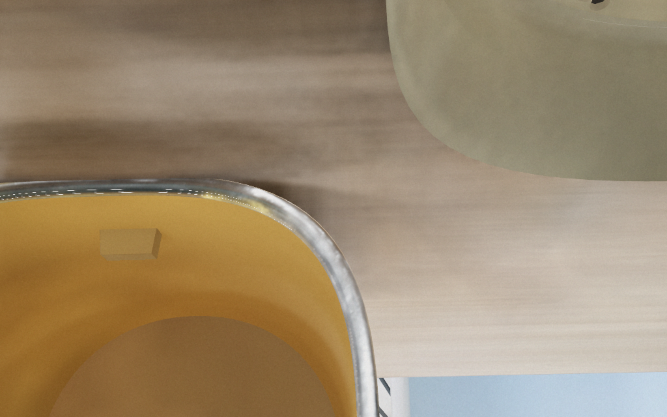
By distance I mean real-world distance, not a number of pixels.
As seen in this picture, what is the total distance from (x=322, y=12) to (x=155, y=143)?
0.064 metres

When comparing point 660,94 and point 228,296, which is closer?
point 660,94

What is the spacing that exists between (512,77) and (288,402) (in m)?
0.209

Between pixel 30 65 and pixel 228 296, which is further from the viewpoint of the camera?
pixel 228 296

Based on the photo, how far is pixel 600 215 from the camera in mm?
223

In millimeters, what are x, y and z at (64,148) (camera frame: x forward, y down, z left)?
(175, -14, 64)

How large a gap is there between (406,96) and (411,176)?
0.096 m

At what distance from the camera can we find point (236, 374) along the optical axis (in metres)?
0.301

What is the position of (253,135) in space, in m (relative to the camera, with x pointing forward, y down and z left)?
(0.170, -0.017, 0.019)

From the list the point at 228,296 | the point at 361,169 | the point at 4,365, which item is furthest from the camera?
the point at 228,296

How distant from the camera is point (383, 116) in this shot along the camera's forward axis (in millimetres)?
163

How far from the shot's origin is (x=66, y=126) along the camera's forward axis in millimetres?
165

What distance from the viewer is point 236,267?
0.816 ft

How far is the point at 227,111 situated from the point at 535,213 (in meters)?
0.105

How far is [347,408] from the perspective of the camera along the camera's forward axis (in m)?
0.260

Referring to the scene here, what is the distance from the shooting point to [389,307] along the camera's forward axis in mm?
327

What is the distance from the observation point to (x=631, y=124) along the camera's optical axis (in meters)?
0.125

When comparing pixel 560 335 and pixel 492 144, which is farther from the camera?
pixel 560 335

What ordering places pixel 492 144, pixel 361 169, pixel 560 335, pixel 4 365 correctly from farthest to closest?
pixel 560 335 > pixel 4 365 > pixel 361 169 > pixel 492 144

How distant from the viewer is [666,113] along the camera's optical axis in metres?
0.126

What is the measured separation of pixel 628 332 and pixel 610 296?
0.275 ft

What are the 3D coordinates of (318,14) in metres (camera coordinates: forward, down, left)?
(0.128, -0.034, 0.003)

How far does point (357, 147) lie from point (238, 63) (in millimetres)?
45
